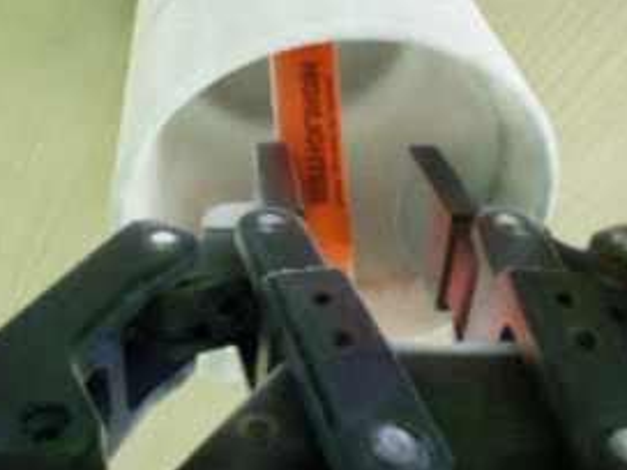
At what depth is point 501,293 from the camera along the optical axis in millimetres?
113

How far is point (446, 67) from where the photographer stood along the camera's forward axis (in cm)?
19.0

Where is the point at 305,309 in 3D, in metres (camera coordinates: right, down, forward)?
(-0.002, 0.010, 0.096)

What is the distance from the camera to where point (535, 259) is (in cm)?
12.2

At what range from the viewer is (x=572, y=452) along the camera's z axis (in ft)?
0.27

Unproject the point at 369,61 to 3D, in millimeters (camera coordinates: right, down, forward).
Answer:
(16, -54, 231)

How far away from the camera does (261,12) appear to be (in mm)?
126

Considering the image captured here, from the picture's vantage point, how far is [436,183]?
15.2 centimetres

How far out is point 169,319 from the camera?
11.9cm

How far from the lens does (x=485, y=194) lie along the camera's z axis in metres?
0.17

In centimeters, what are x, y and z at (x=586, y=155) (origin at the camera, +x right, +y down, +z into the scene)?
(10.2, -3.0, 29.6)

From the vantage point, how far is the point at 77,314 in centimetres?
9.7
